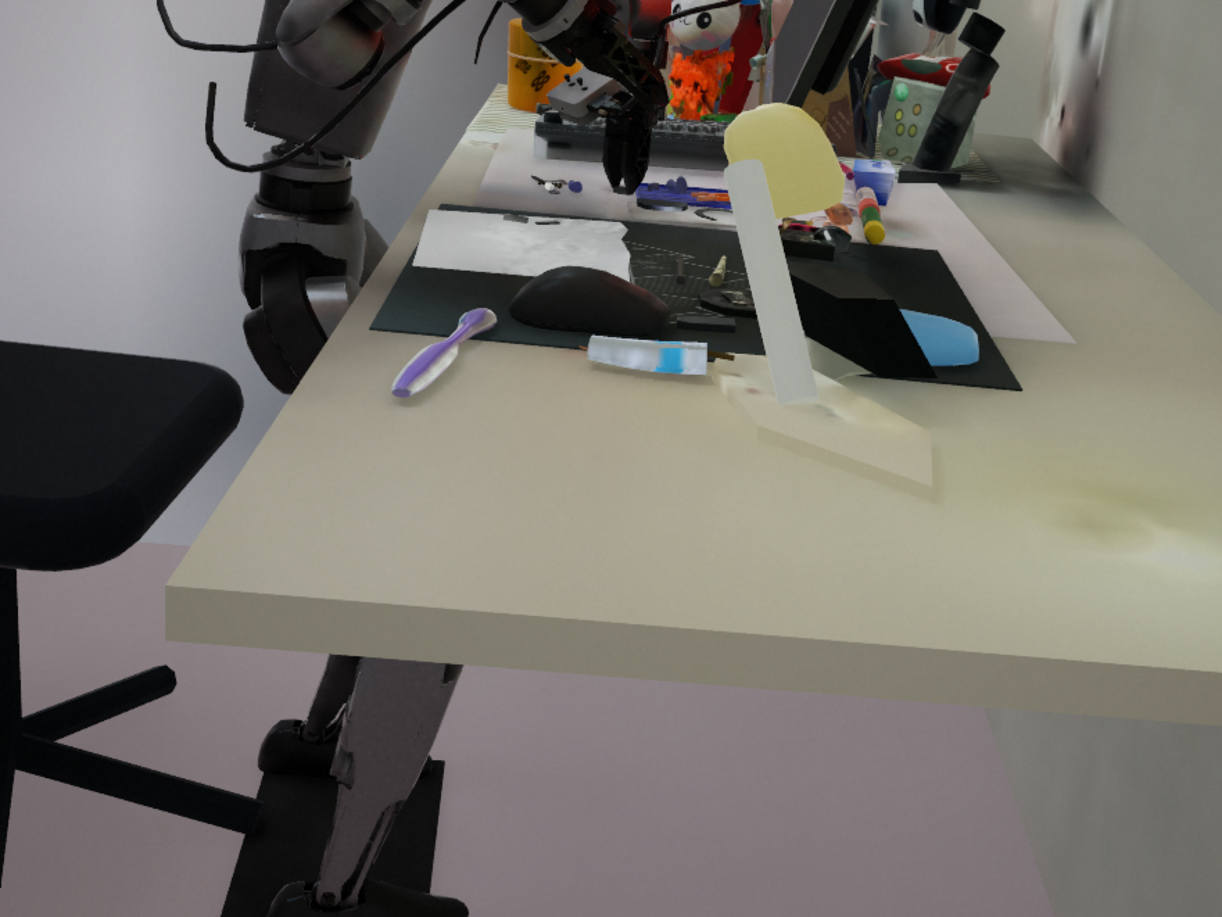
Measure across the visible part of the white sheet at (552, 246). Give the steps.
True size ≈ 18.6 cm
Edges: (420, 238), (629, 252)
Size in the image = √((629 − 420)² + (252 − 238)²) = 209 px
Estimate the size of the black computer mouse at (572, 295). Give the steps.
True size ≈ 11.3 cm
Edges: (518, 291), (665, 304)
Size in the image = √((665 − 518)² + (304 − 291)²) = 148 px
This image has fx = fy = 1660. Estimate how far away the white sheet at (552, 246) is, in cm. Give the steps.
Distance = focal length × true size ÷ size in the image = 1660 × 18.6 ÷ 209 = 147.7 cm
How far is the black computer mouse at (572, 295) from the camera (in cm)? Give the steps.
Distance = focal length × true size ÷ size in the image = 1660 × 11.3 ÷ 148 = 126.7 cm
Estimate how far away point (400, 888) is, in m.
1.732
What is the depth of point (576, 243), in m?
1.509
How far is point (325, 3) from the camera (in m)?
1.267
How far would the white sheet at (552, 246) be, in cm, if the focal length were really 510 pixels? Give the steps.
Distance = focal length × true size ÷ size in the image = 510 × 18.6 ÷ 209 = 45.4 cm
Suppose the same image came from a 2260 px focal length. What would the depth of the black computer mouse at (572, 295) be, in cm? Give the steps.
Distance = focal length × true size ÷ size in the image = 2260 × 11.3 ÷ 148 = 172.6 cm
